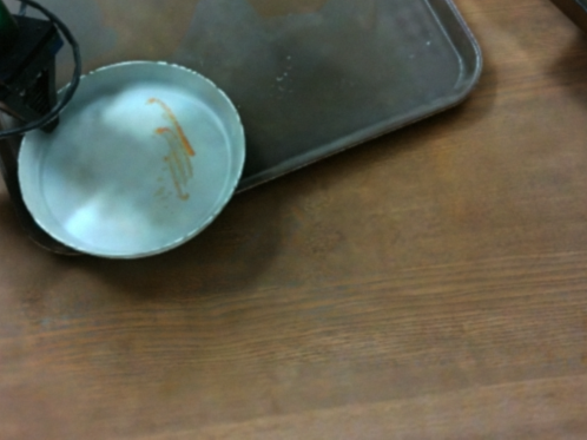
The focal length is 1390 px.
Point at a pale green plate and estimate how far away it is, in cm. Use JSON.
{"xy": [150, 148], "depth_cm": 114.3}
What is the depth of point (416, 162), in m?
1.14
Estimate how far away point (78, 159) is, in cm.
114.4
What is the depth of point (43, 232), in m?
1.12
